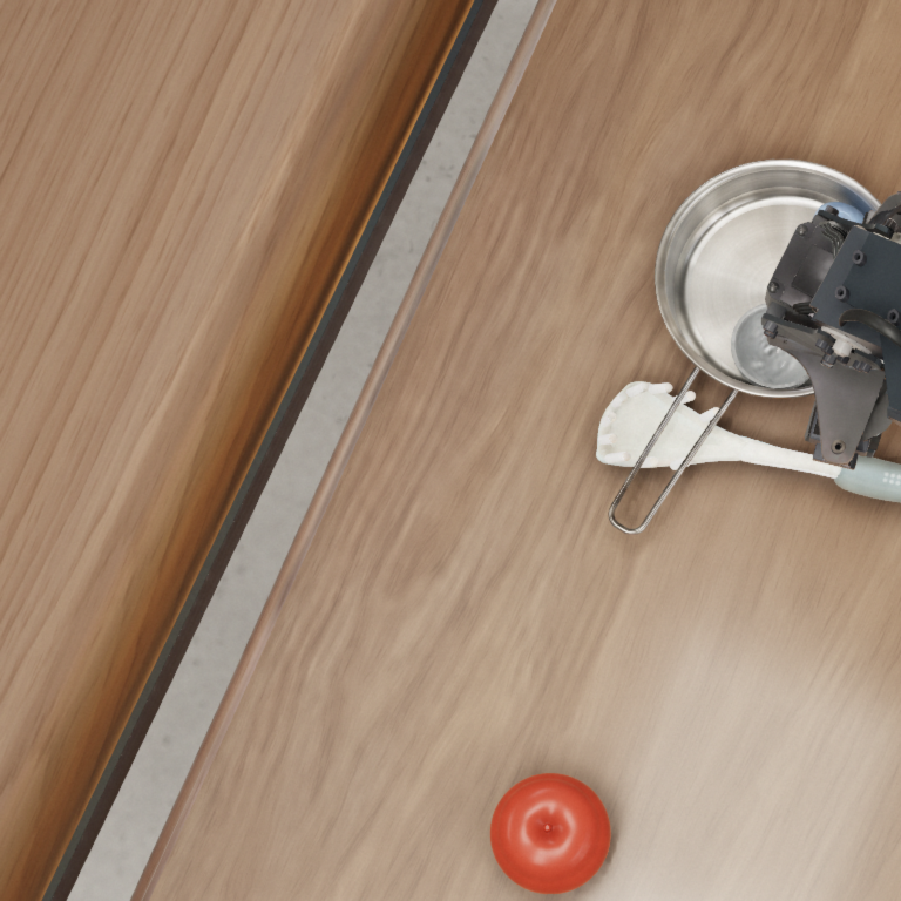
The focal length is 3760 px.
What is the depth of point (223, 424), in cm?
138.8
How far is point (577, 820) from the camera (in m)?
1.40
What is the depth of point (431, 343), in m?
1.49
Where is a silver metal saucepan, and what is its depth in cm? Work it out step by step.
Pixel: (698, 242)
Edges: (681, 475), (792, 159)
Apparent size = sqrt((792 - 681)^2 + (475 - 159)^2) = 335 px
Physical size ≈ 13.4 cm
Distance = focal length * physical size / apparent size = 3760 * 13.4 / 335 = 150.4 cm
